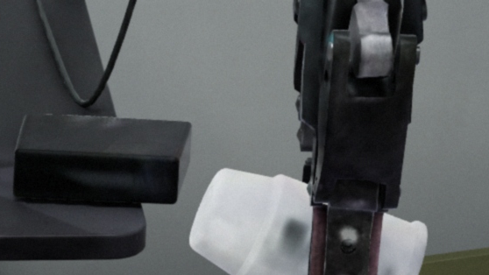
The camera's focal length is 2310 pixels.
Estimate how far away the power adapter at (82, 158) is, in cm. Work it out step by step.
Actual size ≈ 10.2 cm
Opposite edges: (14, 155), (189, 163)
Size in the image = √((189 − 14)² + (163 − 155)²) = 175 px
Distance from the camera = focal length × actual size / size in the image = 2310 × 10.2 / 175 = 134.6 cm
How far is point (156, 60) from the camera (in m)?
2.65
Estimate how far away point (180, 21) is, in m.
2.65
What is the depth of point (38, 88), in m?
1.49
